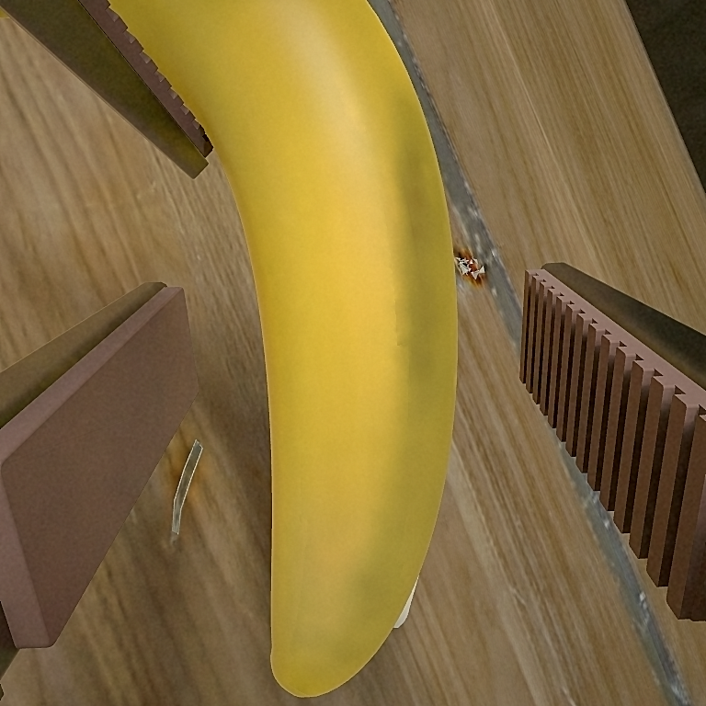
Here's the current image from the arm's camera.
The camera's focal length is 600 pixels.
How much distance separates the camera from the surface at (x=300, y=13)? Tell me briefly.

Estimated at 9.0 cm.

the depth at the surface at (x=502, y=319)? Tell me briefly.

It's 32.9 cm away.

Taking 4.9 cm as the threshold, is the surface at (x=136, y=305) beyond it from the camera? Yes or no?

yes

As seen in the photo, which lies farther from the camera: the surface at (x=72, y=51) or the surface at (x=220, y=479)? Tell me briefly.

The farther one is the surface at (x=220, y=479).

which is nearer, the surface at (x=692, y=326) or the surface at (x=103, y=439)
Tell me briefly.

The surface at (x=103, y=439), it seems.

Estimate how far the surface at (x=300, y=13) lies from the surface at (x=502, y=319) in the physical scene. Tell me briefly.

~25.7 cm

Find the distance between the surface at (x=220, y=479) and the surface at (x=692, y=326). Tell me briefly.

Around 35.6 cm.

